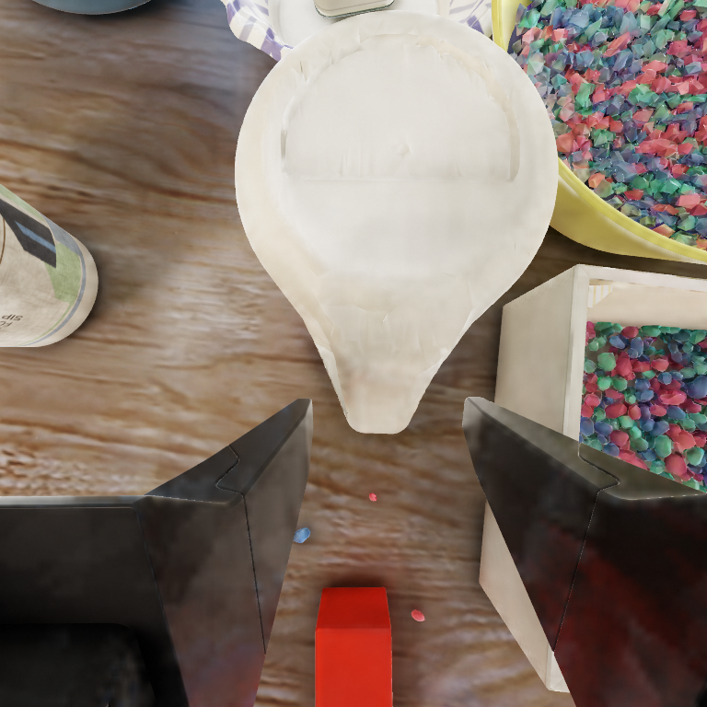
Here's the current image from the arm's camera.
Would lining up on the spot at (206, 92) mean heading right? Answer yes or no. no
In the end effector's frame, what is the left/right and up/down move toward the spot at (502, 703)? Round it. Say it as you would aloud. right six centimetres; down fifteen centimetres
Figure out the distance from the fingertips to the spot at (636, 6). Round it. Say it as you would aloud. twenty-two centimetres
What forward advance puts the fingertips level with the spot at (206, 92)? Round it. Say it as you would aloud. thirteen centimetres
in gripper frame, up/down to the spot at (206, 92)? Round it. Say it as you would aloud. up twelve centimetres
